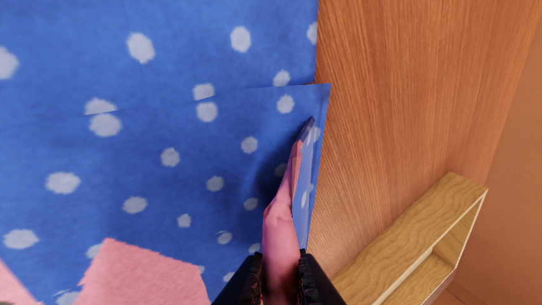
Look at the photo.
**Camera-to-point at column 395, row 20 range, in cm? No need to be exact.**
14cm.

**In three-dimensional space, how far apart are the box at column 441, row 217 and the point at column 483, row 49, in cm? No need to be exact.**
It's about 17cm.

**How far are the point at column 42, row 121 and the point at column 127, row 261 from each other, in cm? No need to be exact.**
My estimate is 7cm.

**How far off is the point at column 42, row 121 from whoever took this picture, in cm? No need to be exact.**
8cm or so.

